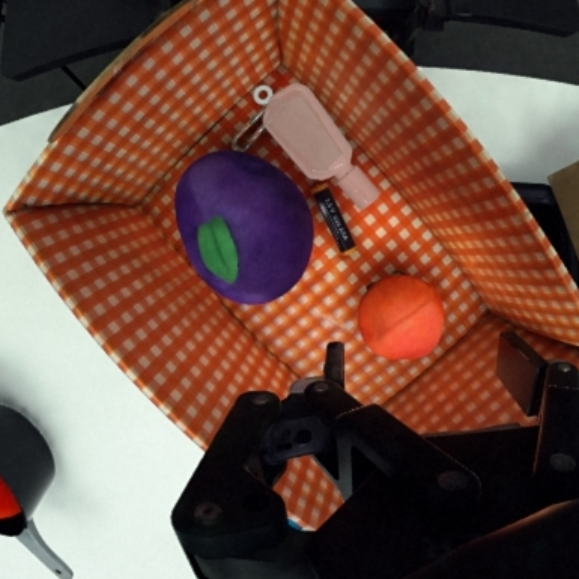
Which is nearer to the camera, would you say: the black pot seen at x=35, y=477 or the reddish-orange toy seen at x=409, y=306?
reddish-orange toy
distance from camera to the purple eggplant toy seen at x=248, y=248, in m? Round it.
0.18
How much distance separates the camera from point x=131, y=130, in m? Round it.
0.18
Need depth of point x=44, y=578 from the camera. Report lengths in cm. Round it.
39
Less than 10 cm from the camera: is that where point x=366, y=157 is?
no
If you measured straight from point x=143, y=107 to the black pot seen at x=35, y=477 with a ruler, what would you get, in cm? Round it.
32
